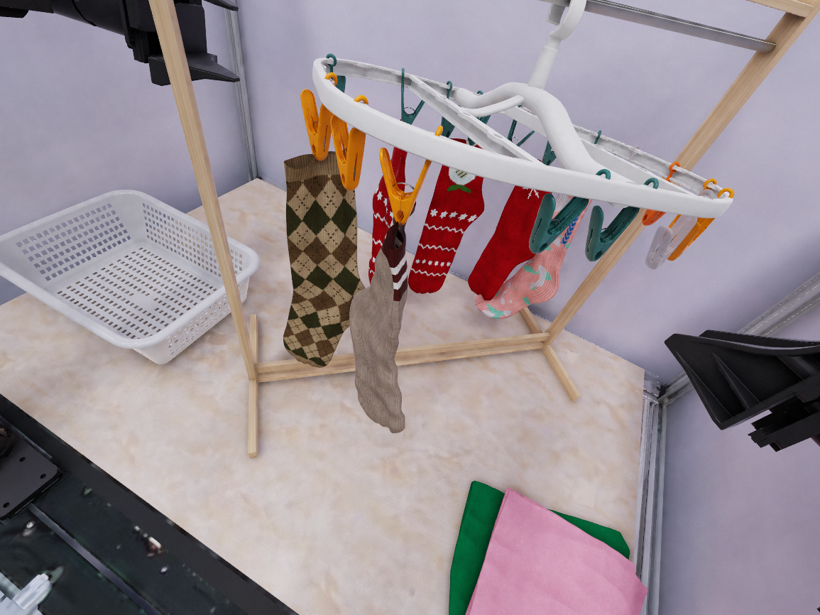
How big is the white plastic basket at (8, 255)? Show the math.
Real span ≈ 34.3 cm
Edges: (46, 216), (220, 320)
Span in pixels = √((220 − 46)² + (320 − 216)²) = 203 px
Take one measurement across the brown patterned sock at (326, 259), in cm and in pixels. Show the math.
Real span ≈ 7.4 cm
Edges: (289, 259), (357, 259)
Span in pixels = 357 − 289 = 68 px
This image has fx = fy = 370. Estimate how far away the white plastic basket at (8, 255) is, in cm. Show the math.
Distance from the camera = focal length × real span / span in pixels = 370 × 34.3 / 203 = 62.5 cm
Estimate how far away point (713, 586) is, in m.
0.511
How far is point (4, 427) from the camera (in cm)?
49.9
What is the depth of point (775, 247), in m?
0.598
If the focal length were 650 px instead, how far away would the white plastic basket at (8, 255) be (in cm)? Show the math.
Distance from the camera = focal length × real span / span in pixels = 650 × 34.3 / 203 = 109.8 cm
